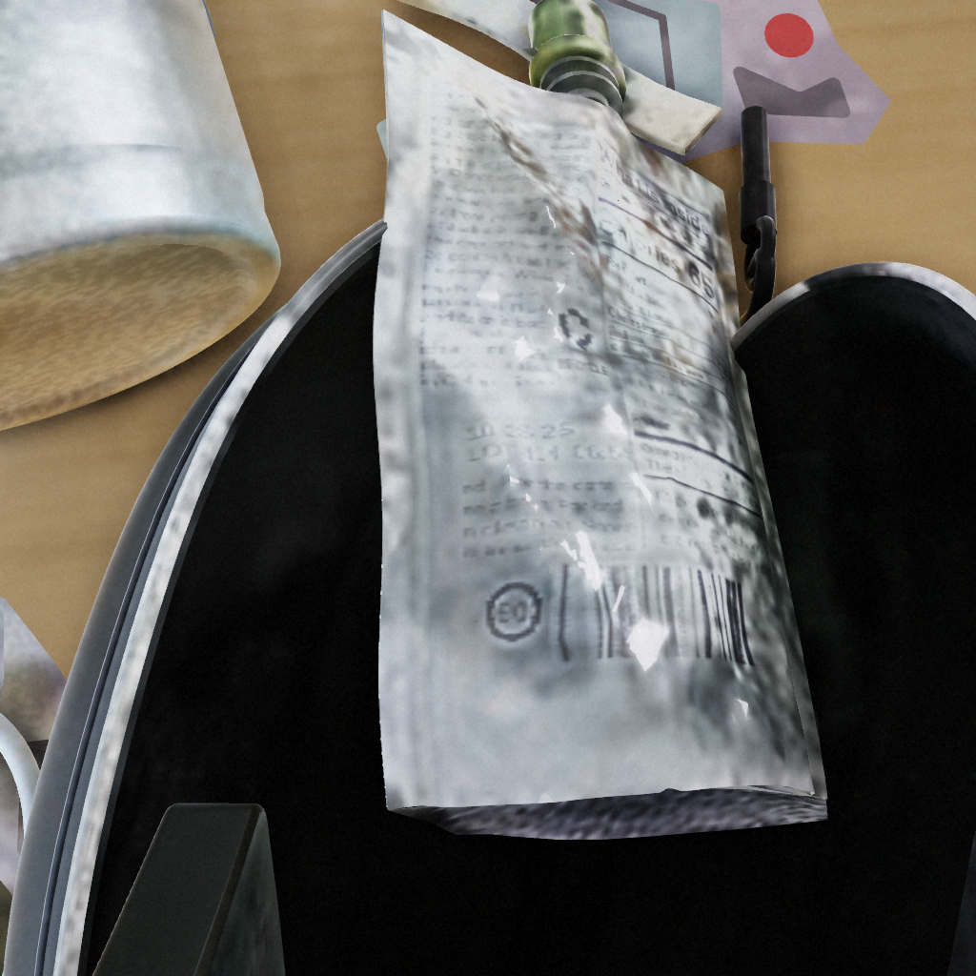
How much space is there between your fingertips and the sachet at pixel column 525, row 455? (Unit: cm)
about 5.2 cm
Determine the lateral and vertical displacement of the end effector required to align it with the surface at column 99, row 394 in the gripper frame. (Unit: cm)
left: 7.2 cm, up: 1.4 cm
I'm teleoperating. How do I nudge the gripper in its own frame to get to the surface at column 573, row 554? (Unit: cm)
left: 0.1 cm, up: 1.1 cm, forward: 3.9 cm
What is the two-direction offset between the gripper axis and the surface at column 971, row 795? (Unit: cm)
right: 5.6 cm, down: 3.1 cm
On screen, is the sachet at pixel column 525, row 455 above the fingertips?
yes
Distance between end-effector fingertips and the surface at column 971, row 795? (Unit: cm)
about 8.2 cm
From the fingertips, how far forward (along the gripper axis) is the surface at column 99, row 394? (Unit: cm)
about 9.2 cm
